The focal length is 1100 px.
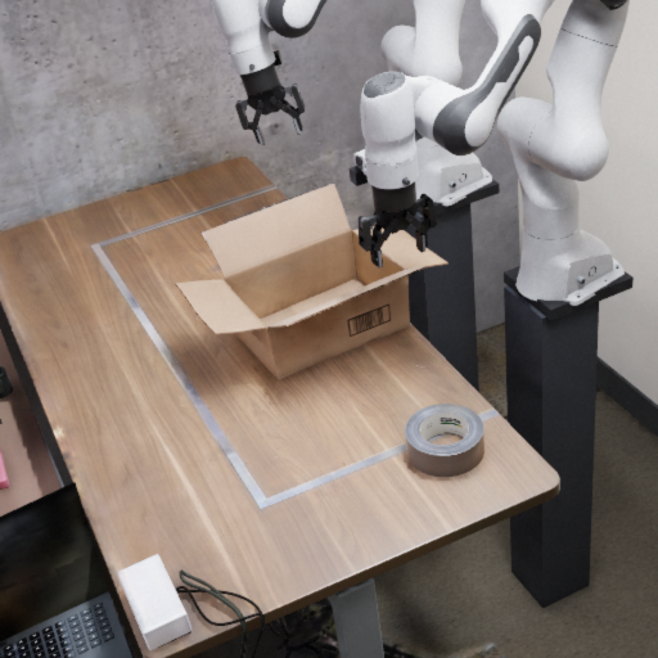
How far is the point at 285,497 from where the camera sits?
1882 millimetres

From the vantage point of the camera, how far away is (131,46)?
8.849 feet

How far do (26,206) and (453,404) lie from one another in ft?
4.49

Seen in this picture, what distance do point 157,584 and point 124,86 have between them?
4.806 ft

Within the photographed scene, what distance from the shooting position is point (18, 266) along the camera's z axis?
262.3 centimetres

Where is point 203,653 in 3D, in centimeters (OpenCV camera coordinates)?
(-31.3, 81.1, 274.5)

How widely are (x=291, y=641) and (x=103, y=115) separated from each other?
139.9 cm

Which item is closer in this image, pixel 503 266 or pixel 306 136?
pixel 306 136

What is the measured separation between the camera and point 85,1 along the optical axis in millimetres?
2600

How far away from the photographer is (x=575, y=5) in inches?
77.54

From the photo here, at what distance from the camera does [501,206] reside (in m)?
3.42

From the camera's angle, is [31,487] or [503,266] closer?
[31,487]

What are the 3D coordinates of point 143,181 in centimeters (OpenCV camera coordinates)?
(-48.8, -38.7, 288.4)

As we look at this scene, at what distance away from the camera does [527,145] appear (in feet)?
6.79

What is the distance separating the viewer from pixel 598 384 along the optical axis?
335.8 centimetres

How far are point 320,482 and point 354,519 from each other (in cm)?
11.1

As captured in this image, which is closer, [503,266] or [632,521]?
[632,521]
